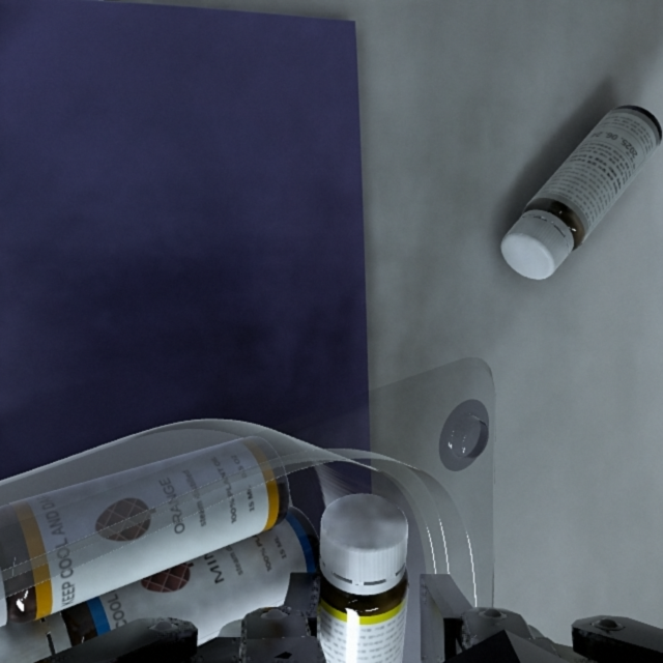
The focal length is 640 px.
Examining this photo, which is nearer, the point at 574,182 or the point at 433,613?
the point at 433,613

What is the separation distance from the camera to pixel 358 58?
7.00 inches

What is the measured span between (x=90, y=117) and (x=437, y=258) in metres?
0.119

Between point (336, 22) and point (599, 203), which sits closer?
point (336, 22)

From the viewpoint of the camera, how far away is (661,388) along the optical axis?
34.5cm

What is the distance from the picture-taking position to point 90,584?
0.421 ft

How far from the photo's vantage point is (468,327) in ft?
0.762

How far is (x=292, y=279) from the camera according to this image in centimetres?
17.6

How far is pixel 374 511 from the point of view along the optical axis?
15.6cm

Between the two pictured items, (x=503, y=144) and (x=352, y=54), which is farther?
(x=503, y=144)

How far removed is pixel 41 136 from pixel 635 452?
1.058ft

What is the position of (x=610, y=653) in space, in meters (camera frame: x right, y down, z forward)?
(0.045, 0.052, 0.104)

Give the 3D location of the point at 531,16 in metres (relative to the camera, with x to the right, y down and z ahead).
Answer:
(0.069, -0.108, 0.219)

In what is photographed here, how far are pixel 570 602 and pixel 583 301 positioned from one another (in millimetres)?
162

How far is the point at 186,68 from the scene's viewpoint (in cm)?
14.6

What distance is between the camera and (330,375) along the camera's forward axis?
19.2 centimetres

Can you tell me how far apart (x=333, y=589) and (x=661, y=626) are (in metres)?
0.368
